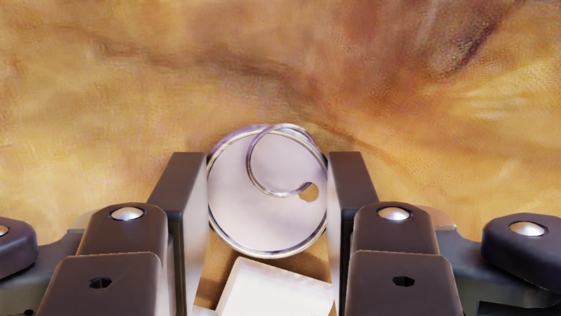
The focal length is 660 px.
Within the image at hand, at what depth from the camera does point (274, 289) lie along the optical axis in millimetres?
165

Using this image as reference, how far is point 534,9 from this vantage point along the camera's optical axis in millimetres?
115

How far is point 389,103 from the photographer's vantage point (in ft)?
0.460

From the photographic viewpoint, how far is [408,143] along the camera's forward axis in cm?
15.2

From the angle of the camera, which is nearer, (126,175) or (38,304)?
(38,304)

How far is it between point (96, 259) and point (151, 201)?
37mm

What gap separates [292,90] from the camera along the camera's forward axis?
15.4 centimetres

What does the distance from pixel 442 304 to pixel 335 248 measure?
55 millimetres

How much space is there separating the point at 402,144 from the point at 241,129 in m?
0.038

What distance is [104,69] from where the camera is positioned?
5.88 inches

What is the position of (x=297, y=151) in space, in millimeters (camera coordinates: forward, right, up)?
(142, 4, 1)

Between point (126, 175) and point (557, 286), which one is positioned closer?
point (557, 286)

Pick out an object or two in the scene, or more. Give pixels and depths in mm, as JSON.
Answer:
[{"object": "white key tag", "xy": [237, 183], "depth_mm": 144}]

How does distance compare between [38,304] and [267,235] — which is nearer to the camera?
[38,304]

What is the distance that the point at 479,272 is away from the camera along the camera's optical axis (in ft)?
0.304

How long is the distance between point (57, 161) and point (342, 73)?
0.232 ft

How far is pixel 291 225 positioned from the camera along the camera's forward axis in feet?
0.482

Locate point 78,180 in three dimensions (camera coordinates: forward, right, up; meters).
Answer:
(0.160, -0.049, -0.005)
